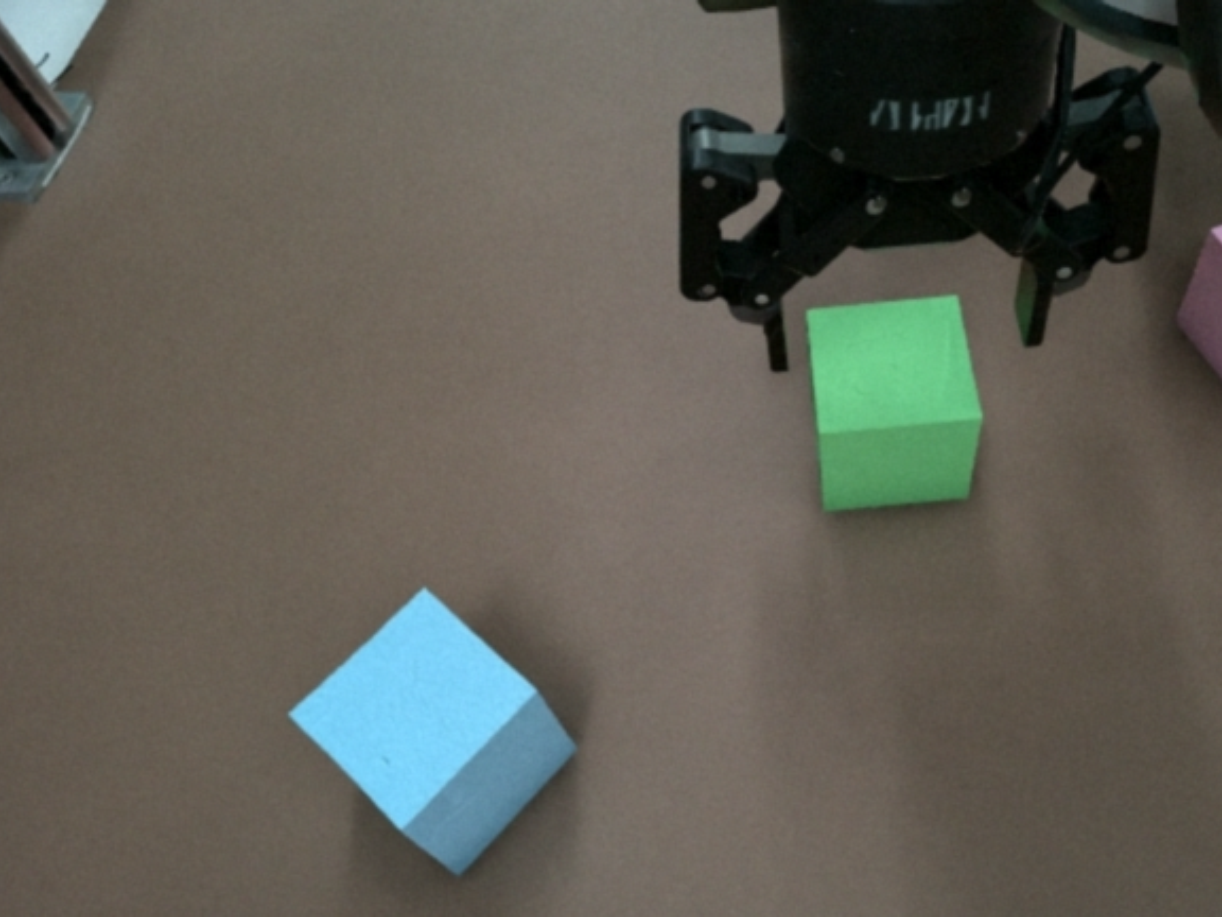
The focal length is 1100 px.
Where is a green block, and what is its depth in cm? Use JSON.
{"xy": [892, 431], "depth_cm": 40.9}
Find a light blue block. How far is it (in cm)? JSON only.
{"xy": [452, 735], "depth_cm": 35.4}
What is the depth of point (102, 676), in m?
0.44
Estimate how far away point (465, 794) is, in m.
0.36
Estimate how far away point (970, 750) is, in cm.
39.9
